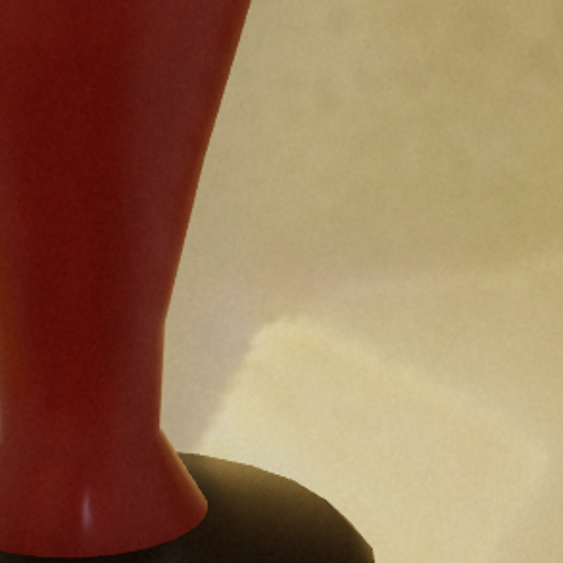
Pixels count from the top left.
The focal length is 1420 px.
**Can you tell how far the spot at pixel column 239, row 414 is from the camera, in mm? Leave out the unit.**
127

**Looking at this photo, is the spot at pixel column 166, row 181 farther from the camera than the spot at pixel column 456, row 293? Write 1 for yes and 0 for no.**
0

**What distance is the spot at pixel column 183, row 352 from the camera at, in mm? Leave out the unit.**
125

**Could you work out the distance between the spot at pixel column 412, row 538 and the spot at pixel column 239, row 414, in mm? Leave out the unit.**
20

**From this vantage point, how far off is the spot at pixel column 277, row 179, in mm? Leave out the unit.**
119

**At what distance from the camera does the spot at pixel column 412, row 538 appear, in mm? Leave out the unit.**
132

**what is distance between the spot at pixel column 183, row 352 and the spot at pixel column 89, row 465
(in mm) Leave out the unit.**
27

